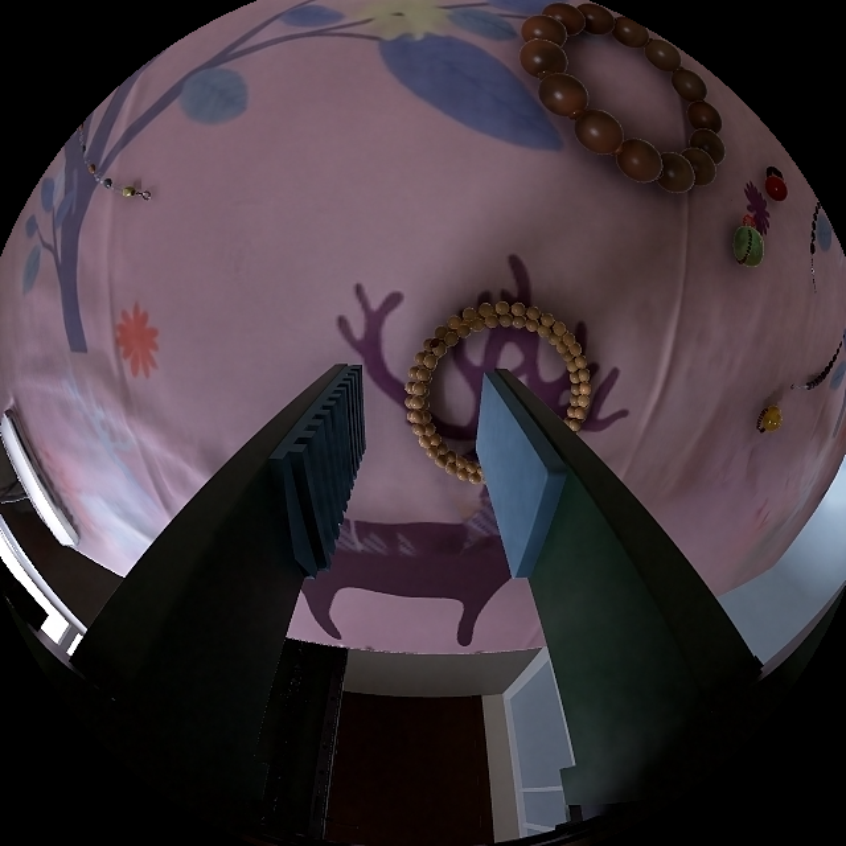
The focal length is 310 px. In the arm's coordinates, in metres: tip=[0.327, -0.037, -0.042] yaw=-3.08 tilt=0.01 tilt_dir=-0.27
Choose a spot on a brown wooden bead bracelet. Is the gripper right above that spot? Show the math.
Brown wooden bead bracelet: pixel (594, 135)
Spot straight below the gripper: (420, 391)
Offset right in the image ≈ 0.050 m
Offset up in the image ≈ 0.088 m
Image right, in the arm's axes = (cos(yaw), sin(yaw)) = (cos(-3.08), sin(-3.08)) = (-0.998, -0.062)
Image up, in the arm's axes = (-sin(yaw), cos(yaw)) = (0.062, -0.998)
Move = offset right · image right + offset up · image up = 0.050 · (-0.998, -0.062) + 0.088 · (0.062, -0.998) = (-0.044, -0.091) m
Target = tip + move = (0.327, -0.037) + (-0.044, -0.091) = (0.283, -0.128) m
Length of the move = √((-0.044)² + (-0.091)²) = 0.101 m
Lined up (within 0.02 m)? 0.101 ≥ 0.02, so no
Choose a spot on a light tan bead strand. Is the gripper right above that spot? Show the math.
Light tan bead strand: pixel (514, 316)
Spot straight below the gripper: (420, 391)
Offset right in the image ≈ 0.029 m
Offset up in the image ≈ 0.024 m
Image right, in the arm's axes = (cos(yaw), sin(yaw)) = (cos(-3.08), sin(-3.08)) = (-0.998, -0.062)
Image up, in the arm's axes = (-sin(yaw), cos(yaw)) = (0.062, -0.998)
Move = offset right · image right + offset up · image up = 0.029 · (-0.998, -0.062) + 0.024 · (0.062, -0.998) = (-0.027, -0.026) m
Target = tip + move = (0.327, -0.037) + (-0.027, -0.026) = (0.300, -0.063) m
Length of the move = √((-0.027)² + (-0.026)²) = 0.037 m
Lined up (within 0.02 m)? 0.037 ≥ 0.02, so no
